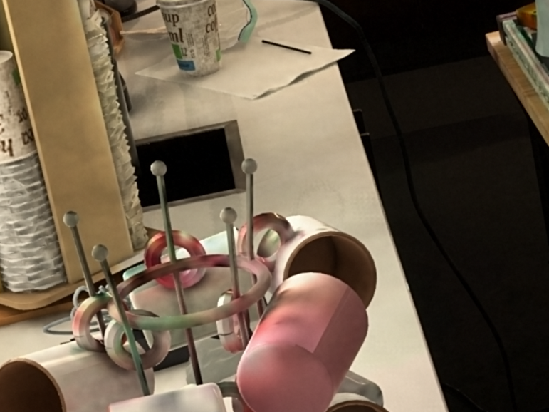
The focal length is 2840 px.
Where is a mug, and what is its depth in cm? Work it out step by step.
Pixel: (315, 313)
Edge pixels: (257, 327), (347, 372)
Size in pixels = sqrt((347 - 257)^2 + (372 - 327)^2) = 101 px
Actual size ≈ 8.4 cm
Distance = focal length * actual size / size in pixels = 2840 * 8.4 / 101 = 236.2 cm
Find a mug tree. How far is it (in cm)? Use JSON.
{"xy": [171, 266], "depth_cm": 249.5}
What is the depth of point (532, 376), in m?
4.958
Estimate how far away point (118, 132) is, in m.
3.318
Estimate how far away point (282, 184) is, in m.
3.571
